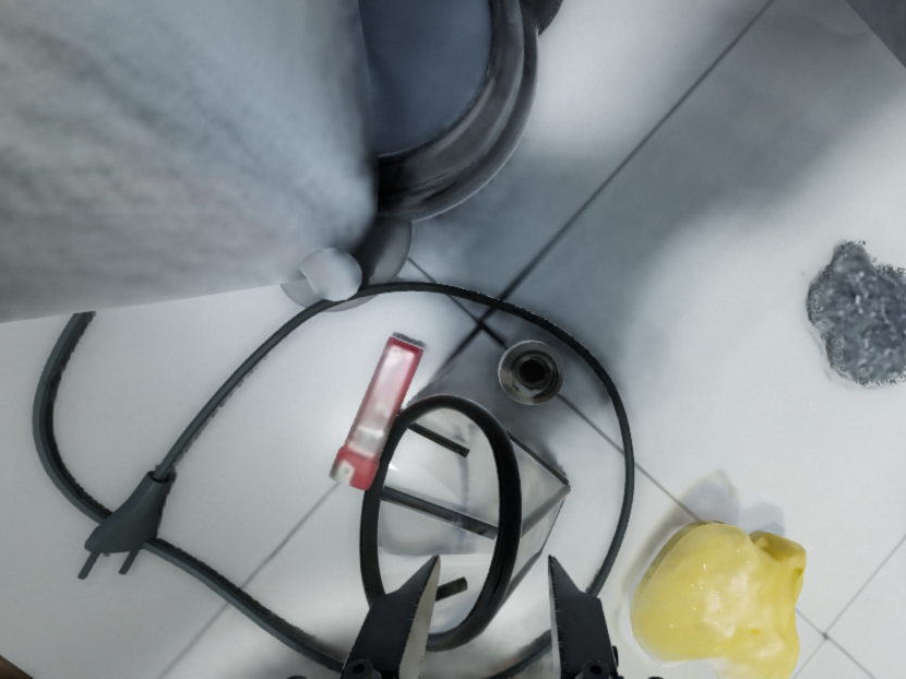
the small hollow metal cylinder est. width ... 1.4 inches.
